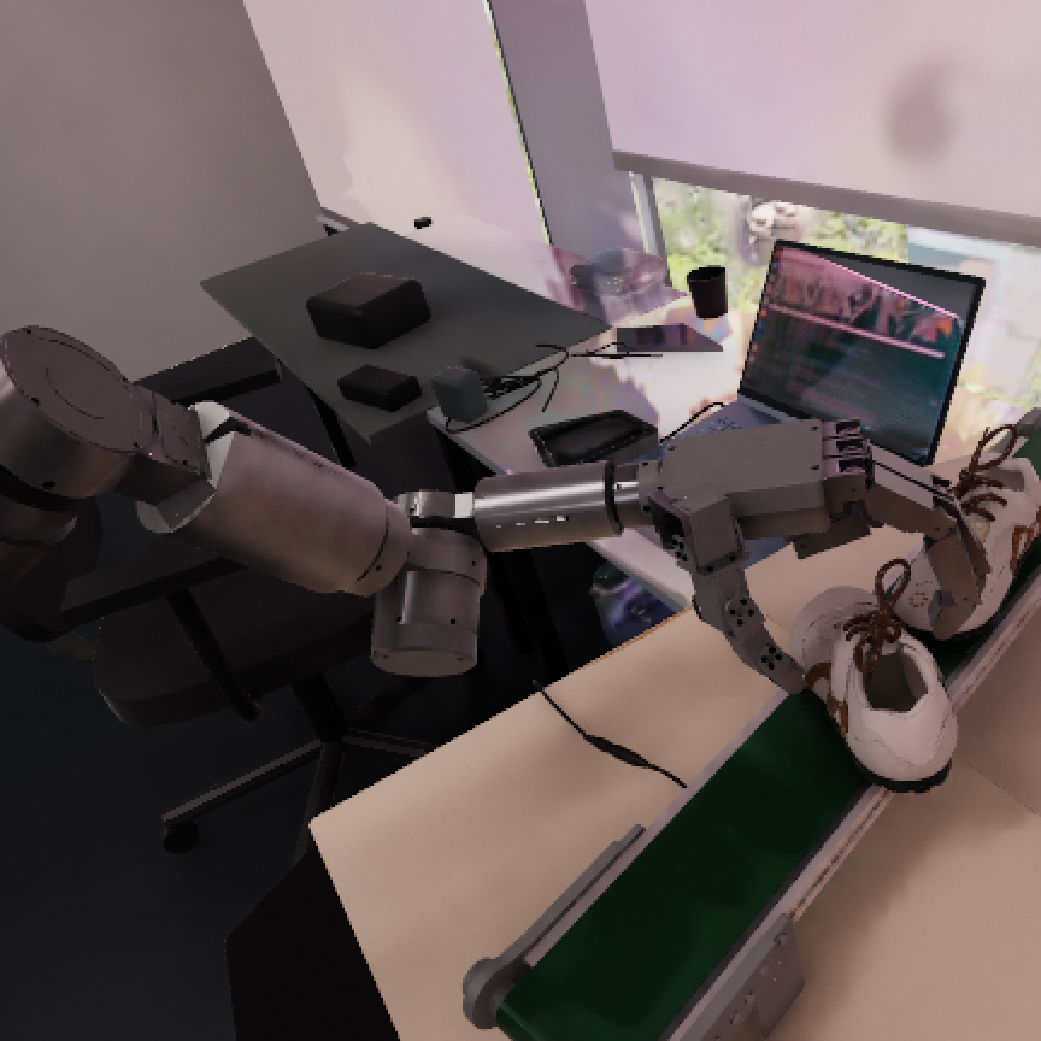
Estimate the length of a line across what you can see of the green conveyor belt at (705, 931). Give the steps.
Physical size: about 13.4 cm
Opposite edges: (622, 838), (782, 1017)
Size in pixels = sqrt((782 - 622)^2 + (1017 - 838)^2) = 240 px
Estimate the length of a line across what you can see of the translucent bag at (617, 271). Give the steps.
Physical size: about 16.1 cm
Opposite edges: (580, 289), (654, 255)
Size in pixels = sqrt((654 - 580)^2 + (289 - 255)^2) = 81 px
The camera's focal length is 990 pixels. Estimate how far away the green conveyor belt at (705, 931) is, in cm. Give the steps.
Distance from the camera = focal length * physical size / size in pixels = 990 * 13.4 / 240 = 55.3 cm
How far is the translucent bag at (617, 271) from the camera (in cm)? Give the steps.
Distance from the camera = focal length * physical size / size in pixels = 990 * 16.1 / 81 = 196.8 cm
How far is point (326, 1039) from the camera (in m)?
0.967
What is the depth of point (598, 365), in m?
1.648
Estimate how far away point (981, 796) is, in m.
0.662
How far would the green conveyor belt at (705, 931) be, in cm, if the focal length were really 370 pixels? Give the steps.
Distance from the camera = focal length * physical size / size in pixels = 370 * 13.4 / 240 = 20.7 cm
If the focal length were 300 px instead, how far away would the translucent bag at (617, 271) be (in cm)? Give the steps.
Distance from the camera = focal length * physical size / size in pixels = 300 * 16.1 / 81 = 59.6 cm
